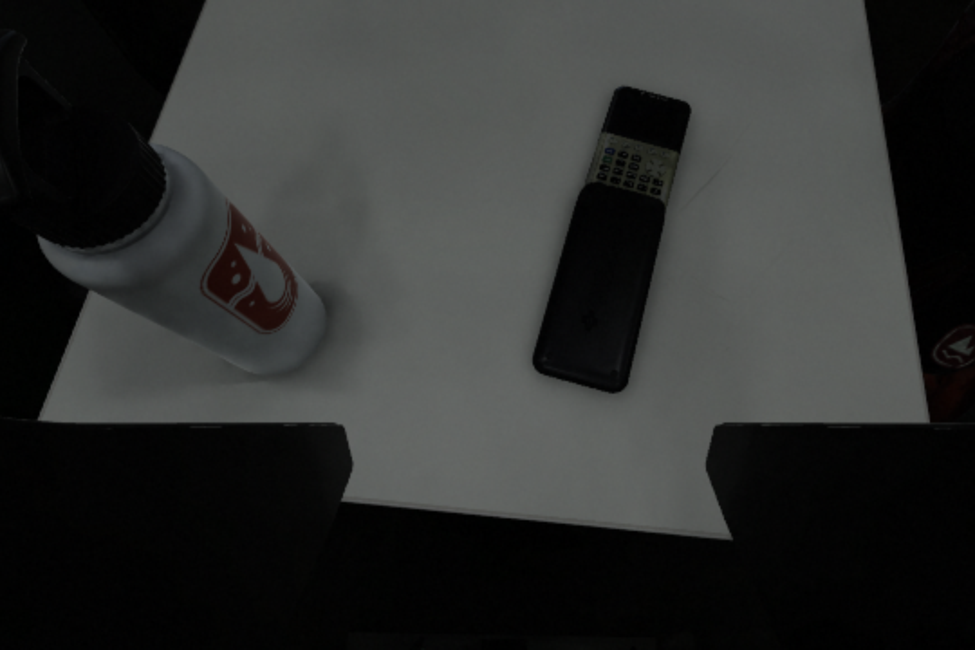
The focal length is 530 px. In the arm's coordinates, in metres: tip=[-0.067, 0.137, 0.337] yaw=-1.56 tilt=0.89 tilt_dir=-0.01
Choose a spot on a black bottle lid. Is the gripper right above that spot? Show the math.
Black bottle lid: at (112, 172)
Where the gripper would land: (518, 495)
Gap right in the picture ~ -0.197 m
Gap up in the picture ~ 0.139 m
Picture right, in the arm's axes = (cos(yaw), sin(yaw)) = (cos(-1.56), sin(-1.56)) = (0.011, -1.000)
Picture up, in the arm's axes = (-sin(yaw), cos(yaw)) = (1.000, 0.011)
Move = gap right * picture right + gap up * picture up = -0.197 * (0.011, -1.000) + 0.139 * (1.000, 0.011) = (0.137, 0.199) m
Goal = tip + move = (-0.067, 0.137) + (0.137, 0.199) = (0.070, 0.336) m
Length of the move = sqrt(0.137**2 + 0.199**2) = 0.242 m
Lined up (within 0.02 m)? 0.242 >= 0.02, so no
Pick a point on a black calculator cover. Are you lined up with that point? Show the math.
Black calculator cover: at (571, 333)
Where the gripper would land: (518, 495)
Gap right in the picture ~ 0.045 m
Gap up in the picture ~ 0.136 m
Picture right, in the arm's axes = (cos(yaw), sin(yaw)) = (cos(-1.56), sin(-1.56)) = (0.011, -1.000)
Picture up, in the arm's axes = (-sin(yaw), cos(yaw)) = (1.000, 0.011)
Move = gap right * picture right + gap up * picture up = 0.045 * (0.011, -1.000) + 0.136 * (1.000, 0.011) = (0.136, -0.044) m
Goal = tip + move = (-0.067, 0.137) + (0.136, -0.044) = (0.069, 0.093) m
Length of the move = sqrt(0.136**2 + (-0.044)**2) = 0.143 m
Lined up (within 0.02 m)? 0.143 >= 0.02, so no
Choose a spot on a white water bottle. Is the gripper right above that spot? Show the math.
White water bottle: at (194, 232)
Where the gripper would land: (518, 495)
Gap right in the picture ~ -0.179 m
Gap up in the picture ~ 0.130 m
Picture right, in the arm's axes = (cos(yaw), sin(yaw)) = (cos(-1.56), sin(-1.56)) = (0.011, -1.000)
Picture up, in the arm's axes = (-sin(yaw), cos(yaw)) = (1.000, 0.011)
Move = gap right * picture right + gap up * picture up = -0.179 * (0.011, -1.000) + 0.130 * (1.000, 0.011) = (0.128, 0.180) m
Goal = tip + move = (-0.067, 0.137) + (0.128, 0.180) = (0.061, 0.317) m
Length of the move = sqrt(0.128**2 + 0.180**2) = 0.221 m
Lined up (within 0.02 m)? 0.221 >= 0.02, so no
